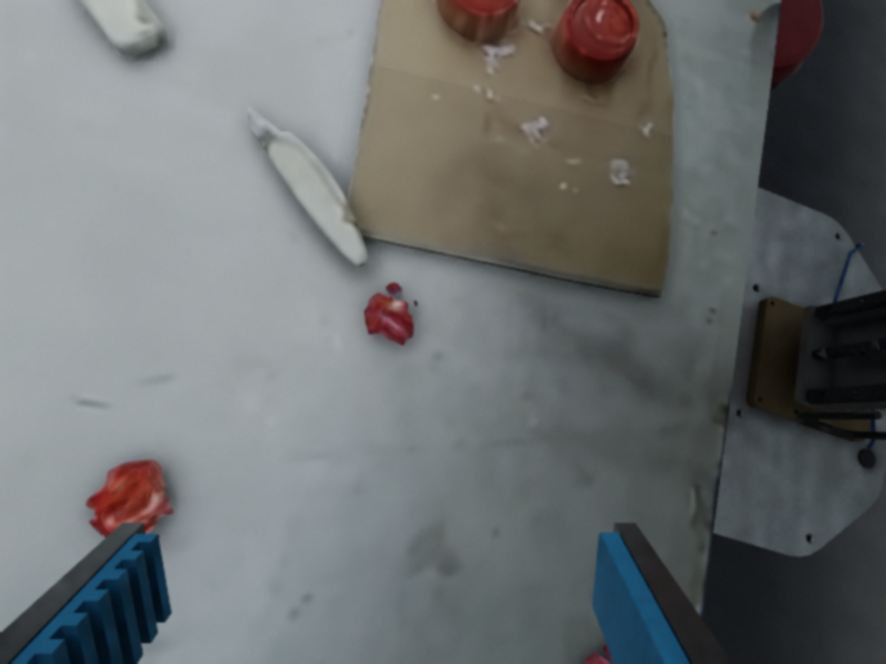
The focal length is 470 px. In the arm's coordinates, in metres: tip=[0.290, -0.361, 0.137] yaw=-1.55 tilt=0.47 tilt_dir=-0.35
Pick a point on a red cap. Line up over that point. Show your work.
Red cap: pixel (595, 49)
Spot straight below the gripper: (364, 487)
Offset right in the picture ~ 0.099 m
Offset up in the picture ~ 0.196 m
Picture right, in the arm's axes = (cos(yaw), sin(yaw)) = (cos(-1.55), sin(-1.55)) = (0.021, -1.000)
Picture up, in the arm's axes = (-sin(yaw), cos(yaw)) = (1.000, 0.021)
Move = offset right * picture right + offset up * picture up = 0.099 * (0.021, -1.000) + 0.196 * (1.000, 0.021) = (0.198, -0.095) m
Goal = tip + move = (0.290, -0.361) + (0.198, -0.095) = (0.488, -0.456) m
Length of the move = sqrt(0.198**2 + (-0.095)**2) = 0.220 m
Lined up before moving (within 0.02 m)? 0.220 >= 0.02, so no
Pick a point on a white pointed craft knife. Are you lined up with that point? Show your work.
White pointed craft knife: pixel (291, 151)
Spot straight below the gripper: (364, 487)
Offset right in the picture ~ -0.034 m
Offset up in the picture ~ 0.133 m
Picture right, in the arm's axes = (cos(yaw), sin(yaw)) = (cos(-1.55), sin(-1.55)) = (0.021, -1.000)
Picture up, in the arm's axes = (-sin(yaw), cos(yaw)) = (1.000, 0.021)
Move = offset right * picture right + offset up * picture up = -0.034 * (0.021, -1.000) + 0.133 * (1.000, 0.021) = (0.132, 0.037) m
Goal = tip + move = (0.290, -0.361) + (0.132, 0.037) = (0.422, -0.324) m
Length of the move = sqrt(0.132**2 + 0.037**2) = 0.137 m
Lined up (within 0.02 m)? 0.137 >= 0.02, so no
